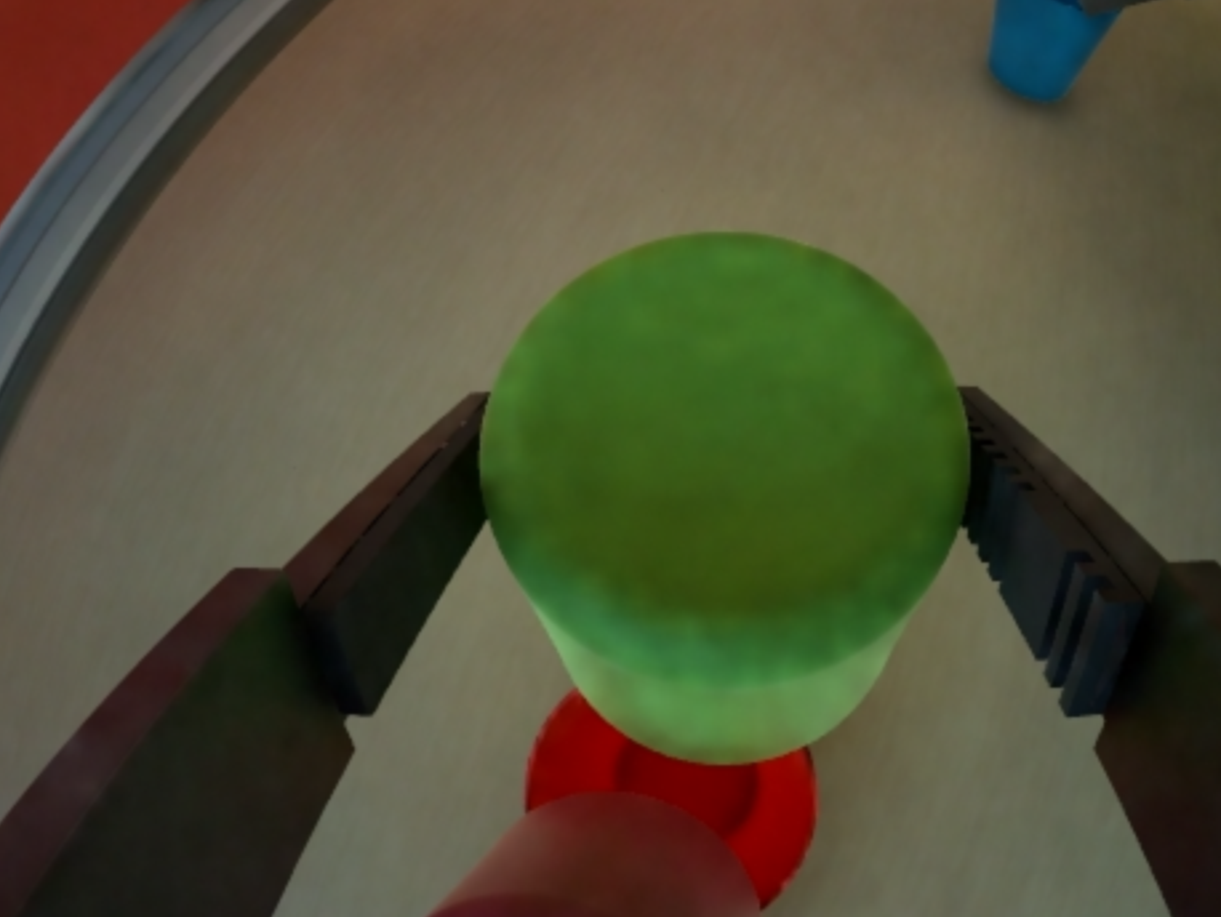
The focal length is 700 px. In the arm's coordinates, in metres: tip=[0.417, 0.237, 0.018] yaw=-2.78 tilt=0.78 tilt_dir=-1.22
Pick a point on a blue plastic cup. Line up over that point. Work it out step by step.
Blue plastic cup: pixel (1038, 22)
Spot straight below the gripper: (726, 571)
Error right in the picture: about 0.181 m
Error up in the picture: about 0.305 m
Picture right, in the arm's axes = (cos(yaw), sin(yaw)) = (cos(-2.78), sin(-2.78)) = (-0.935, -0.354)
Picture up, in the arm's axes = (-sin(yaw), cos(yaw)) = (0.354, -0.935)
Move = error right * picture right + error up * picture up = 0.181 * (-0.935, -0.354) + 0.305 * (0.354, -0.935) = (-0.061, -0.349) m
Goal = tip + move = (0.417, 0.237) + (-0.061, -0.349) = (0.356, -0.112) m
Distance to move = sqrt((-0.061)^2 + (-0.349)^2) = 0.354 m
Lined up before the move (within 0.02 m)? 0.354 >= 0.02, so no
